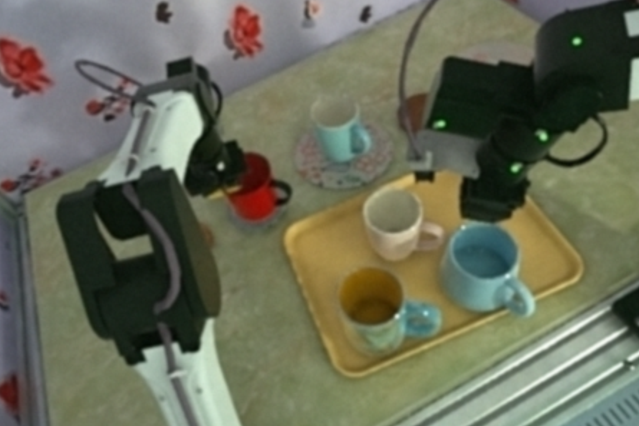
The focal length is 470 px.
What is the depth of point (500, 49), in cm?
95.4
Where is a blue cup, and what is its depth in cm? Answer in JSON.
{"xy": [484, 251], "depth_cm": 69.8}
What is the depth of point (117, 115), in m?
0.976
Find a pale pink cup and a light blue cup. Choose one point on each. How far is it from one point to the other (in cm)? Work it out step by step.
Pale pink cup: pixel (388, 208), depth ≈ 71.9 cm
Light blue cup: pixel (345, 131), depth ≈ 78.2 cm
Difference in the image plane ≈ 13.8 cm
Depth difference = 78.2 - 71.9 = 6.3 cm
Straight-line distance = sqrt(difference in the image plane^2 + depth difference^2) = sqrt(13.8^2 + 6.3^2) = 15.2 cm
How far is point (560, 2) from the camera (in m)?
0.975
